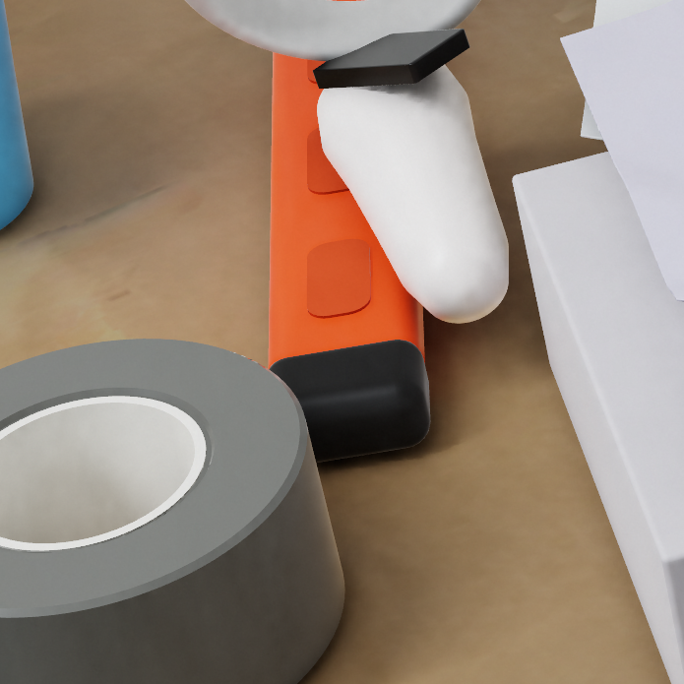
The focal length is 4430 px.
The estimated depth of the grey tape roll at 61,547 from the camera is 1046 millimeters.
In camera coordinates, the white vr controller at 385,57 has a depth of 1186 millimeters.
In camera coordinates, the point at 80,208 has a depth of 1273 millimeters.
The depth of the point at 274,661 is 1054 millimeters.
